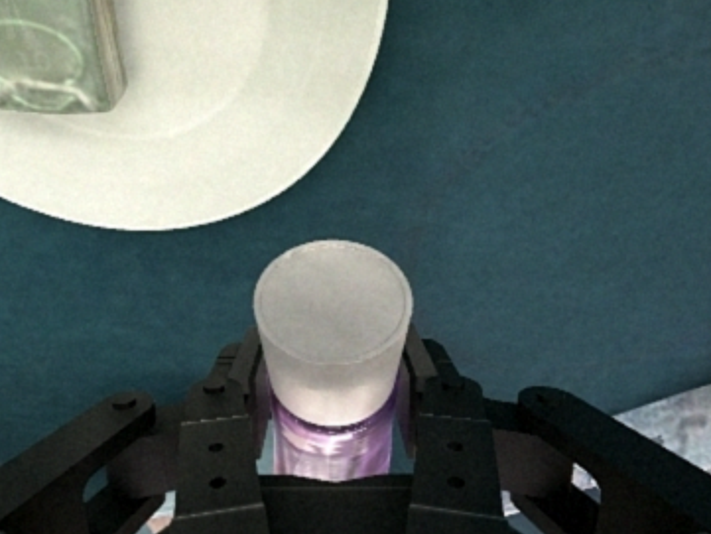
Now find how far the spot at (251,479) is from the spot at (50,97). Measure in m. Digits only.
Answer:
0.171
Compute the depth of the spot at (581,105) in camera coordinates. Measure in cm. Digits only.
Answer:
24.0
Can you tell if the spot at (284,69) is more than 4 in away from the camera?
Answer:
Yes.
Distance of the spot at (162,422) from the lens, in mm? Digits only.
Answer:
107
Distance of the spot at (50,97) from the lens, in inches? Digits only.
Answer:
7.2
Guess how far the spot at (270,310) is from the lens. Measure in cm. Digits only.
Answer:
10.9
